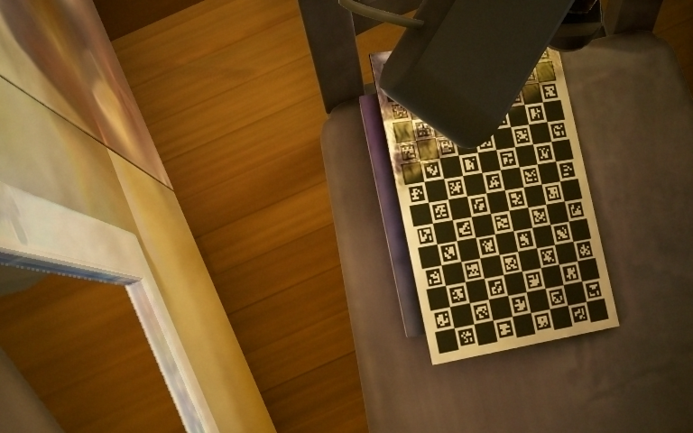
| depth offset the spot at pixel (307, 143) relative to the spot at pixel (576, 131) | 0.490m |
| closer: the spot at pixel (503, 253) or the spot at pixel (164, 199) | The spot at pixel (503, 253) |
| range the spot at pixel (576, 131) to the spot at pixel (503, 253) | 0.142m |
